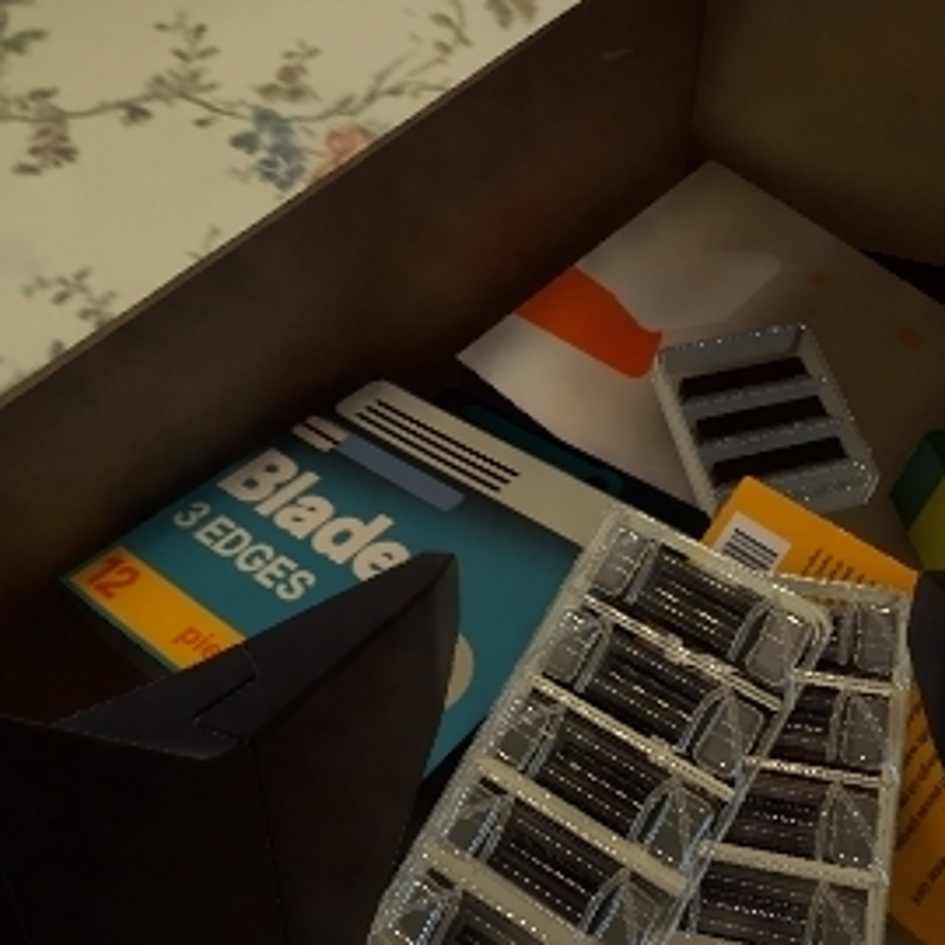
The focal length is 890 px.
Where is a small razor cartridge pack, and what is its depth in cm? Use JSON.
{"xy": [771, 432], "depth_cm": 21.9}
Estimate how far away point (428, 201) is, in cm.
19.2
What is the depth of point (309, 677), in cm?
7.0
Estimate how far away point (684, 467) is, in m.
0.222
